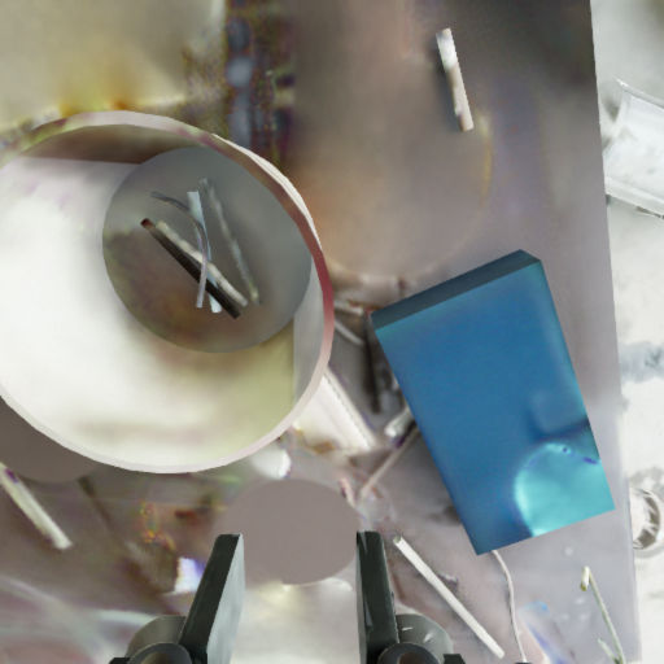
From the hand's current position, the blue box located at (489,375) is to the right.
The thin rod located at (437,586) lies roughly 181 mm from the fingertips.
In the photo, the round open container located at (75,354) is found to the left of the gripper.
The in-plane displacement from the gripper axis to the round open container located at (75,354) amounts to 86 mm left and 45 mm up.
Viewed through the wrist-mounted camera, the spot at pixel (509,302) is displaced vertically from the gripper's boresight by 61 mm up.
